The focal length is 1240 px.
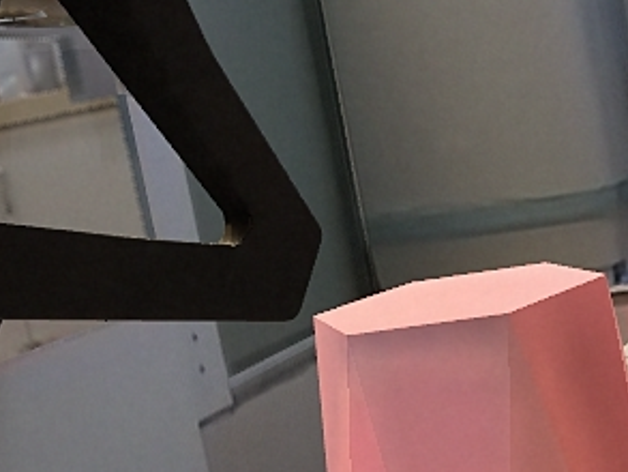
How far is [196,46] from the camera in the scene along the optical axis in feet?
0.513

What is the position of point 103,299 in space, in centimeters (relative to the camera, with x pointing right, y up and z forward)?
(-2.4, -0.7, 14.6)

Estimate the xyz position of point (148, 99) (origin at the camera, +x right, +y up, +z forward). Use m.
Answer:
(-0.021, 0.017, 0.158)

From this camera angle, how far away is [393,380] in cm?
19.9

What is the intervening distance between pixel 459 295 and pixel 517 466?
37 millimetres

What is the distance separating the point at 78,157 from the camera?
62.02 inches

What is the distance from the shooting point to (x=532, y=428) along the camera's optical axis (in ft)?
0.635

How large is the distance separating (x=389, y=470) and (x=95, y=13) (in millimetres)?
90

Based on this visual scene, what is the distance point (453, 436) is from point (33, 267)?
0.279 feet

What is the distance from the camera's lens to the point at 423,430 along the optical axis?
19.7 cm

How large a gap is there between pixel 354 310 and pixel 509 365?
0.041m

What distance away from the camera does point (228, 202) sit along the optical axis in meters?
0.167

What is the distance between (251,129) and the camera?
16.5 centimetres

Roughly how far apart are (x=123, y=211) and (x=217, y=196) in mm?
1493

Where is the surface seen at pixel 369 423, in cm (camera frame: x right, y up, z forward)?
(0.9, -3.1, 20.1)

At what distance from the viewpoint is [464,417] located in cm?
19.5

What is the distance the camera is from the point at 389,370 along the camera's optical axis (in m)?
0.199
